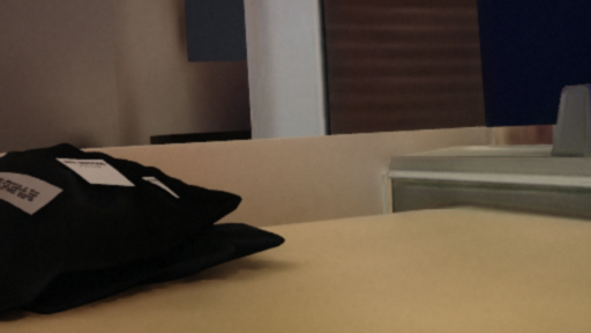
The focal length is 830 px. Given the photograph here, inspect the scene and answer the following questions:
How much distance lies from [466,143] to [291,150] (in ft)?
0.894

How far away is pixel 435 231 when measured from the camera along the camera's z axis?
77.1 centimetres

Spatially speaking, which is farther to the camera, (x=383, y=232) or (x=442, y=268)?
(x=383, y=232)

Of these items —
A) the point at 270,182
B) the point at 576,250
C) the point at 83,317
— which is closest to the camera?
the point at 83,317

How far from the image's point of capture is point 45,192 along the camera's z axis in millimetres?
480

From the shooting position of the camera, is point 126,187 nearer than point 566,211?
Yes

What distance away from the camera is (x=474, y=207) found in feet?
3.071

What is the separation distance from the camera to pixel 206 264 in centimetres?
56.9

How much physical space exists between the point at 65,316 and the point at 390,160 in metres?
0.668

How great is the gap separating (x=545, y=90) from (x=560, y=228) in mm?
175

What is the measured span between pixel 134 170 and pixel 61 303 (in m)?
0.183

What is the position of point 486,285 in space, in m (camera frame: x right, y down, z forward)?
(0.116, 0.072, 0.503)

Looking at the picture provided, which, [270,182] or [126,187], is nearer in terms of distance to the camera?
[126,187]

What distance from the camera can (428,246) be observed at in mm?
677

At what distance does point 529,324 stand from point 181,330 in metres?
0.175

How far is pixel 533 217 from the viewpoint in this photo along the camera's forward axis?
0.837m

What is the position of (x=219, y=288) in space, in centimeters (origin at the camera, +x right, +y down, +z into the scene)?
(-5.0, 8.0, 54.3)

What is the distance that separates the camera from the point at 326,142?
1063 millimetres

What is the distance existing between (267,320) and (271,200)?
1.945 feet

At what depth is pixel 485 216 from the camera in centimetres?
87.3

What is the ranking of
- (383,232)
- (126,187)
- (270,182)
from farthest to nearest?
(270,182)
(383,232)
(126,187)

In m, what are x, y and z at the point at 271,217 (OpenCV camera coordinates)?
(-0.029, 0.064, 1.031)

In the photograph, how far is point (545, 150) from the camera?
910mm
